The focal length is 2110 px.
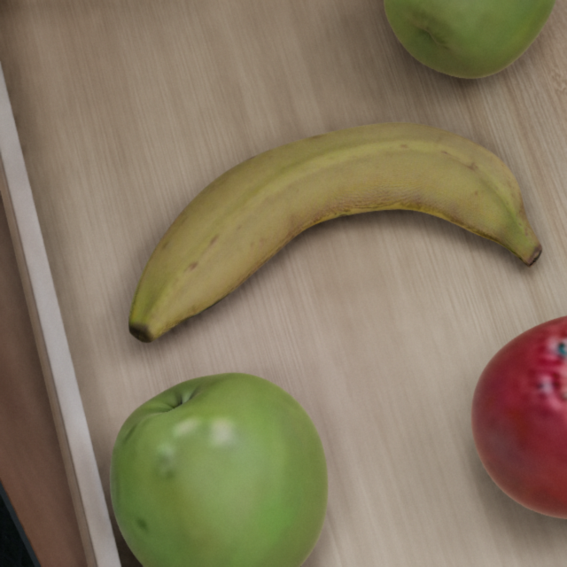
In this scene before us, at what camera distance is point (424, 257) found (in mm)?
867

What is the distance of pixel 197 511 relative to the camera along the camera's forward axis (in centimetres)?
72.8

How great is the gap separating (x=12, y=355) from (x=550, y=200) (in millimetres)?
234

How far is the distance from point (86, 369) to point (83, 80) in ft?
0.44

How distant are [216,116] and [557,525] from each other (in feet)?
0.73

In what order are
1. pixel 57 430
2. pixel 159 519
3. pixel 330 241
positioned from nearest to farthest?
1. pixel 159 519
2. pixel 57 430
3. pixel 330 241

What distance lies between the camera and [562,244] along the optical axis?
876mm

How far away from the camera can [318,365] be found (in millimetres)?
839

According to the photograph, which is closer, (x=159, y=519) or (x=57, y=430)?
(x=159, y=519)

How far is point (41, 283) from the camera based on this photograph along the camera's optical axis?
806mm

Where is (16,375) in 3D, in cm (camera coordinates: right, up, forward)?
(-10.5, -3.6, 82.7)

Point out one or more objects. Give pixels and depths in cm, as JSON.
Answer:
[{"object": "yellow banana", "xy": [357, 179], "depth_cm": 84.6}, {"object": "green apple", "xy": [247, 486], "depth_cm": 73.0}]

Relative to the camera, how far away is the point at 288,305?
0.85 m

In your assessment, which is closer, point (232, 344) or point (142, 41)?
point (232, 344)

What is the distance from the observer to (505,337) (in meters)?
0.85

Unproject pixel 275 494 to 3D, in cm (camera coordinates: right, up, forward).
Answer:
(-0.3, -7.3, 73.4)

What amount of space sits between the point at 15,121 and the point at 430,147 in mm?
173

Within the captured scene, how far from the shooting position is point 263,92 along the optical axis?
89.6 centimetres
